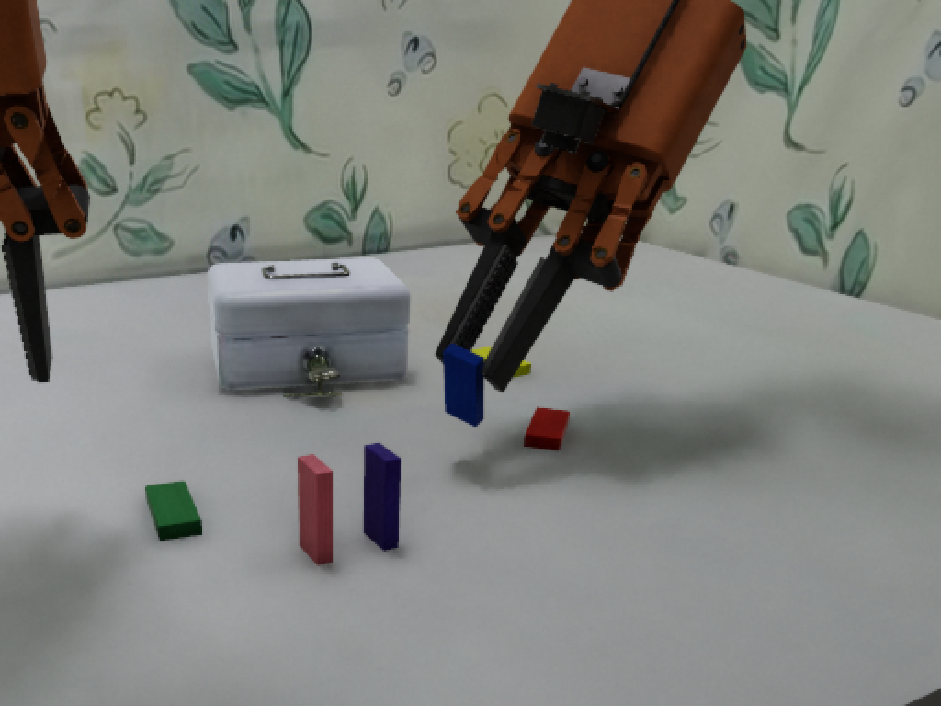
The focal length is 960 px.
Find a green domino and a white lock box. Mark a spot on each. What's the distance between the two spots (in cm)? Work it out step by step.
Green domino: at (177, 499), depth ≈ 43.8 cm
White lock box: at (254, 331), depth ≈ 57.1 cm
Offset in the image plane ≈ 9.4 cm
Depth offset = 57.1 - 43.8 = 13.3 cm
Total distance = √(offset in the image plane² + depth offset²) = √(9.4² + 13.3²) = 16.3 cm
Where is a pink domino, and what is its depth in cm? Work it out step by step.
Position in the image: (315, 528)
Edge pixels: (315, 455), (315, 562)
Apparent span = 562 - 455 = 107 px
True span ≈ 4.5 cm
Distance = focal length × true span / apparent span = 960 × 4.5 / 107 = 40.4 cm
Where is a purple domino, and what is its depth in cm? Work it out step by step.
Position in the image: (386, 506)
Edge pixels: (382, 445), (382, 549)
Apparent span = 549 - 445 = 104 px
True span ≈ 4.5 cm
Distance = focal length × true span / apparent span = 960 × 4.5 / 104 = 41.5 cm
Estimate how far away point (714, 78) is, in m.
0.448
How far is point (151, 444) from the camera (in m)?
0.515
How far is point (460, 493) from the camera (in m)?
0.463
